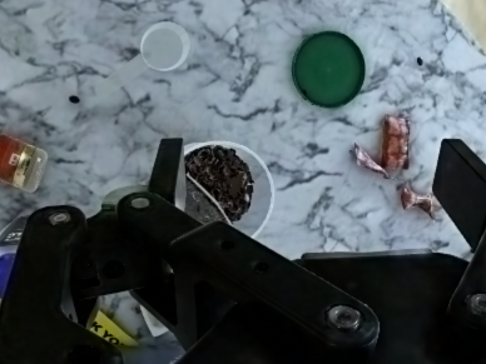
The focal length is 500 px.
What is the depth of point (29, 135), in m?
0.48
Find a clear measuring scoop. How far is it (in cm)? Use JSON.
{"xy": [168, 41], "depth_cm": 49.3}
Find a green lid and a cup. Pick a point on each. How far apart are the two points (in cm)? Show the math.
Green lid: pixel (328, 51), depth ≈ 52.8 cm
Cup: pixel (259, 175), depth ≈ 43.6 cm
Offset across the image ≈ 15.7 cm
Depth offset = 52.8 − 43.6 = 9.2 cm
Total distance = √(offset across the image² + depth offset²) = √(15.7² + 9.2²) = 18.2 cm
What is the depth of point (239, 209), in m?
0.45
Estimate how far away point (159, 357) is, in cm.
51.6
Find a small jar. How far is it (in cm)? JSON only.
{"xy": [24, 171], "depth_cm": 44.4}
